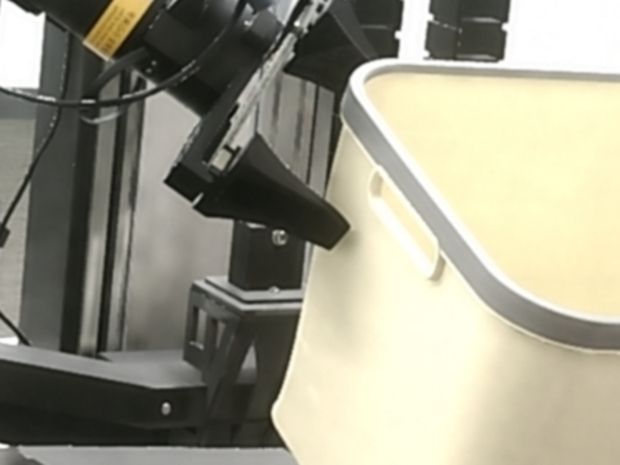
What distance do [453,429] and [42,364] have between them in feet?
1.97

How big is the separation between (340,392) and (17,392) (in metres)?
0.48

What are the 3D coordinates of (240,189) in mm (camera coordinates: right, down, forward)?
(-34, -21, 1550)

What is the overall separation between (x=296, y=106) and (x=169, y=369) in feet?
0.66

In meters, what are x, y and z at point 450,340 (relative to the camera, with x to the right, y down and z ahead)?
(0.066, 0.051, 1.461)

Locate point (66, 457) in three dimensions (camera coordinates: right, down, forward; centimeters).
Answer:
(-14.2, 13.1, 181.6)

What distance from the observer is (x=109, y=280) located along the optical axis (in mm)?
2130

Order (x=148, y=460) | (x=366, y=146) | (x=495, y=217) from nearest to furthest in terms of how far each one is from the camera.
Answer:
(x=366, y=146) → (x=495, y=217) → (x=148, y=460)

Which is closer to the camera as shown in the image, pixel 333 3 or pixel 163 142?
pixel 333 3

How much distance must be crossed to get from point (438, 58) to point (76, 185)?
1.142ft

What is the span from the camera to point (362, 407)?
1549 millimetres

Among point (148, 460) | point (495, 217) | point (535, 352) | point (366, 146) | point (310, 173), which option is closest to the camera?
point (535, 352)

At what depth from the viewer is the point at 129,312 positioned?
2134mm

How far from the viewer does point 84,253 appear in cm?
211.2

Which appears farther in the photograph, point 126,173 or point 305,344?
point 126,173

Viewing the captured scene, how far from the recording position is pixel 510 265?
168.4 centimetres

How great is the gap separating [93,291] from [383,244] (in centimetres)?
62.6

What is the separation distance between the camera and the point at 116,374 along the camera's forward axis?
205.8 centimetres

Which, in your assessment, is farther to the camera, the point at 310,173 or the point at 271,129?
the point at 310,173

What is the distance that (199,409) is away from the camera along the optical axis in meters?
2.07

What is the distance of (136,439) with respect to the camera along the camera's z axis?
2.11 m

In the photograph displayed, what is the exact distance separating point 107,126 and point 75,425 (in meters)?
0.20

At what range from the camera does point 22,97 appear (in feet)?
5.03
